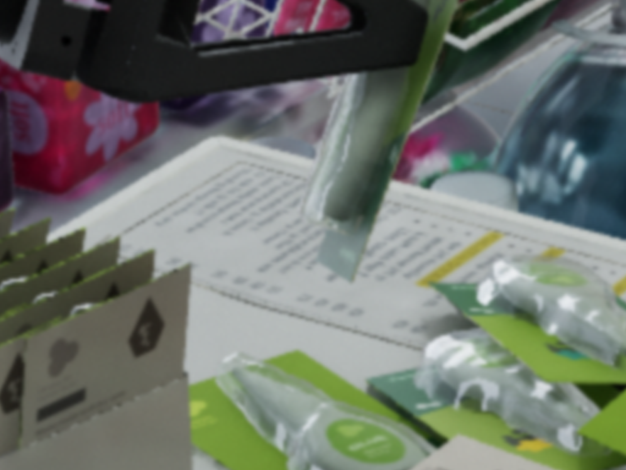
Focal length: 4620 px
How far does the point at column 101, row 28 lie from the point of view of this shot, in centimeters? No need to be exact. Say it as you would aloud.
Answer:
One hundred fifteen centimetres.
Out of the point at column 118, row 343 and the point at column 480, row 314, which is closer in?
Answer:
The point at column 118, row 343.
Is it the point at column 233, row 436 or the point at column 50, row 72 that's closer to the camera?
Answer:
The point at column 50, row 72.
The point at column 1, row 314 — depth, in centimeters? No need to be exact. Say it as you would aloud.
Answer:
One hundred twenty-five centimetres.
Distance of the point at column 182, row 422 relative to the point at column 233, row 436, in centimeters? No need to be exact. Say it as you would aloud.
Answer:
Thirteen centimetres.
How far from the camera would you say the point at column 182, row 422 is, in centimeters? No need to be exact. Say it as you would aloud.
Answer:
One hundred twenty-eight centimetres.
